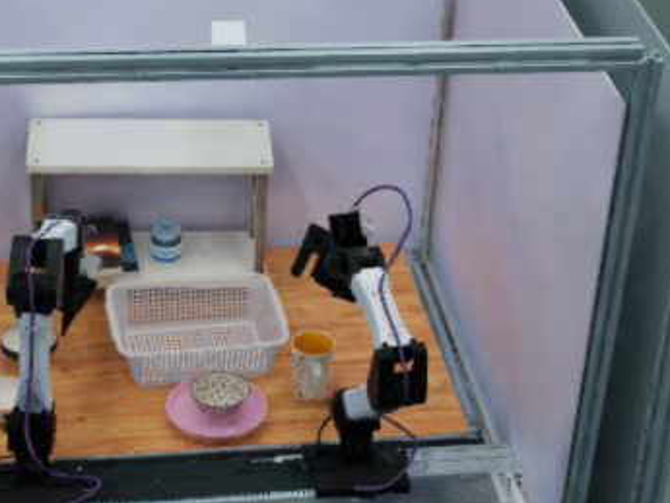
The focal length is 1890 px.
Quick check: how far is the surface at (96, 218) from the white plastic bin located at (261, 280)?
about 0.43m
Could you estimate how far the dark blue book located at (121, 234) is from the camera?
about 4.13m
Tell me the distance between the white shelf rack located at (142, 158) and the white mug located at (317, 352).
about 0.54m
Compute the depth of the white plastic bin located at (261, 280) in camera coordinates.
about 3.97m
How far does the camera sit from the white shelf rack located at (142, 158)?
about 3.88m
